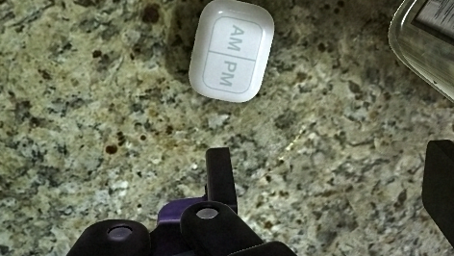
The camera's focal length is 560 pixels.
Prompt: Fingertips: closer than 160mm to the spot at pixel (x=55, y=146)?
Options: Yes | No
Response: No

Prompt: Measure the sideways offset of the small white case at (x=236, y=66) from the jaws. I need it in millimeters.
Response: left 19mm

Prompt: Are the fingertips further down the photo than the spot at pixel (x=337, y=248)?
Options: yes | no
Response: no

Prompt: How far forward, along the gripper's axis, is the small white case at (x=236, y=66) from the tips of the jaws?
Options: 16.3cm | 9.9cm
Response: 16.3cm

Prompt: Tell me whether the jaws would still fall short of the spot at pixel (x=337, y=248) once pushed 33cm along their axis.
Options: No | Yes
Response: No

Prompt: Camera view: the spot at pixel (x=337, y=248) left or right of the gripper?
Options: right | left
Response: right

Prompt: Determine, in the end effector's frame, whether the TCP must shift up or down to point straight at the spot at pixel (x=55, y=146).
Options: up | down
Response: down

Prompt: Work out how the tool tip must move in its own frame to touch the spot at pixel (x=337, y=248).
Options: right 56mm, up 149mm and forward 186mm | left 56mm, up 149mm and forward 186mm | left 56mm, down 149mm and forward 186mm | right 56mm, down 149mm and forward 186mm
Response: right 56mm, down 149mm and forward 186mm

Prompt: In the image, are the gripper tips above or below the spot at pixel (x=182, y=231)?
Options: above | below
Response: above

